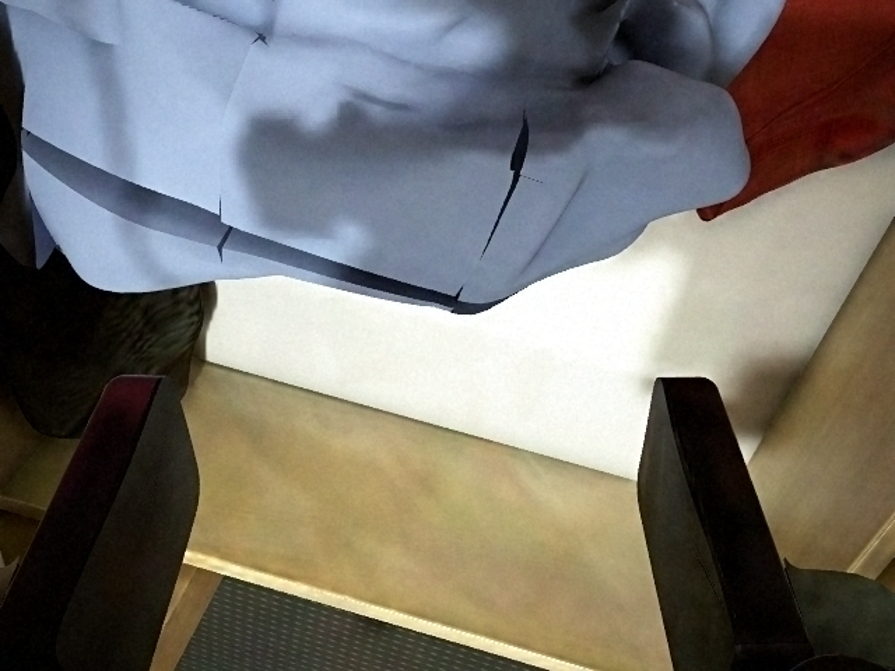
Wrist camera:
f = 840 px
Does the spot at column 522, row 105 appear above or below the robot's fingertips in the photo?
Above

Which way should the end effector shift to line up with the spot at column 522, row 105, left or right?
Right

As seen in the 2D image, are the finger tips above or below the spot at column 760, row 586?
Above

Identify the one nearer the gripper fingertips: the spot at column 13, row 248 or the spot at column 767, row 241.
The spot at column 13, row 248

